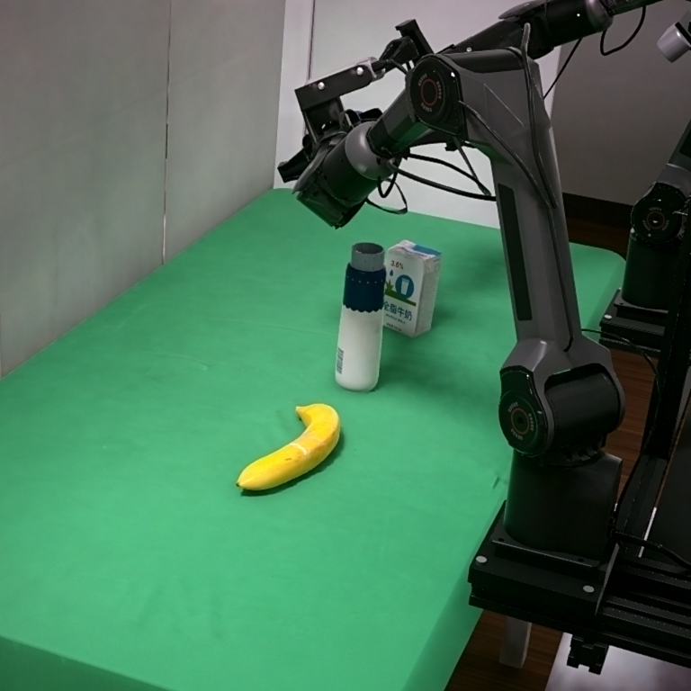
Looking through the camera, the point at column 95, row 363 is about 153 centimeters away.
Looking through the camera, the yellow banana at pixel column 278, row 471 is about 130 centimeters away.
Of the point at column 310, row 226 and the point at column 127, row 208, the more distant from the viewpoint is the point at column 310, row 226.
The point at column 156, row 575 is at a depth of 117 centimeters.
